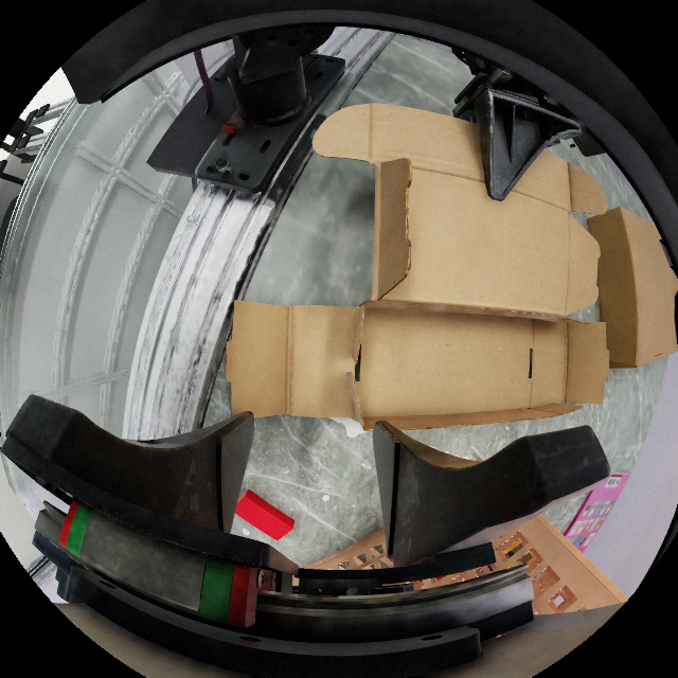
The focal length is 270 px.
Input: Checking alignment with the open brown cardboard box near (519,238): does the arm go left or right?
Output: right
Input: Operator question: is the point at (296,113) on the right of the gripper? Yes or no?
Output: no
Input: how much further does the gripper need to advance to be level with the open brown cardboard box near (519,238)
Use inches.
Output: 3.4 inches
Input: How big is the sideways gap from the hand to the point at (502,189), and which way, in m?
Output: right: 0.128 meters
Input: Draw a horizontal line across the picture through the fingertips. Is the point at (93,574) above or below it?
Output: below
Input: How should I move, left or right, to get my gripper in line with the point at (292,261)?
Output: left
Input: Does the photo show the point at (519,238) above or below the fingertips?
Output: above
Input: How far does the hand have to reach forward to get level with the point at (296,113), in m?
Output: 0.176 meters
